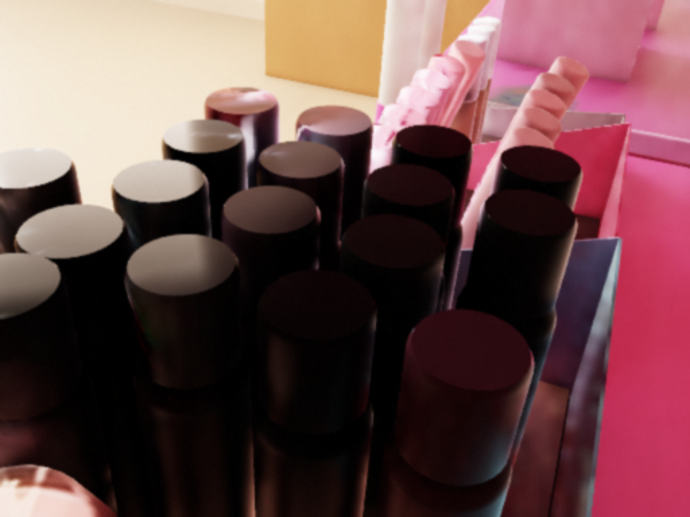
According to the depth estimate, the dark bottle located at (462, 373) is 0.155 m from the camera.
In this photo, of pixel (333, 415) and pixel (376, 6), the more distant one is pixel (376, 6).
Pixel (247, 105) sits 0.271 m from the camera.
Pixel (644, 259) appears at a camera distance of 0.435 m.
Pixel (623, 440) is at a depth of 0.312 m.
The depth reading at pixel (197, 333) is 0.179 m.
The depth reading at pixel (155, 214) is 0.209 m.
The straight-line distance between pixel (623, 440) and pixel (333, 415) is 0.191 m.
